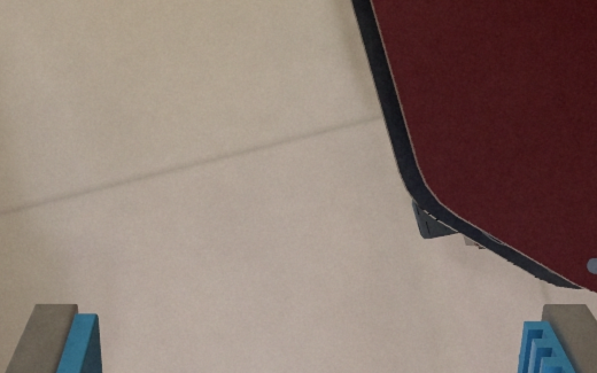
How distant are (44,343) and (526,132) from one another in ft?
2.134

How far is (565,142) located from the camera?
72.8 cm

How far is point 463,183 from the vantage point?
0.722m

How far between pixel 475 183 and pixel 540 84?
0.313 feet

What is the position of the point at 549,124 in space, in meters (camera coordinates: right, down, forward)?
(0.199, -0.050, 0.728)

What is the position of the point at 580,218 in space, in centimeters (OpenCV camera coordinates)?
(22.1, 2.4, 72.5)

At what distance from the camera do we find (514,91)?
2.388 ft

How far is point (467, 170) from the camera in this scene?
723mm

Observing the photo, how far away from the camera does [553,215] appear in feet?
2.375

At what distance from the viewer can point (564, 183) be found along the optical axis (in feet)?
2.381

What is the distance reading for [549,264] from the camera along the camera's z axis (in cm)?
72.2

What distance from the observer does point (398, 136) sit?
816 millimetres

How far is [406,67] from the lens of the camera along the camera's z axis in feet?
2.378

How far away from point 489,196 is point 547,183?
0.154 ft

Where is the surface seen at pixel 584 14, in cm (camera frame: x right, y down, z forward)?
(23.1, -13.9, 73.4)
